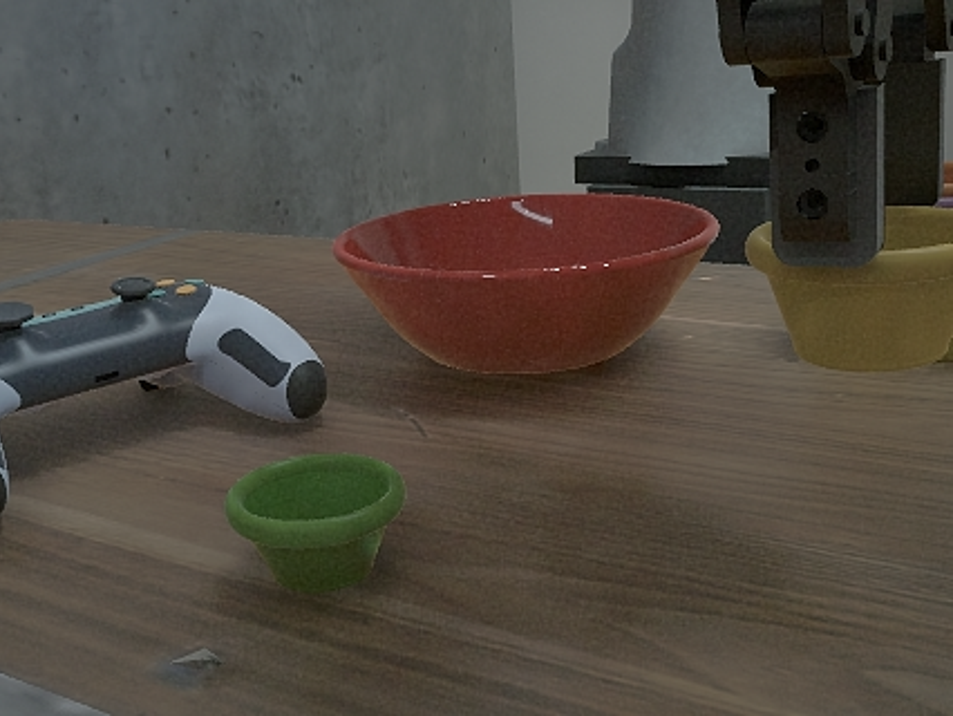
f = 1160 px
### Width across the green stacking cup at pixel (x=343, y=529), please. No need to be exact.
4 cm.

### Compare the red bowl with the green stacking cup at pixel (x=343, y=529): which one is closer to the camera?
1. the green stacking cup
2. the red bowl
1

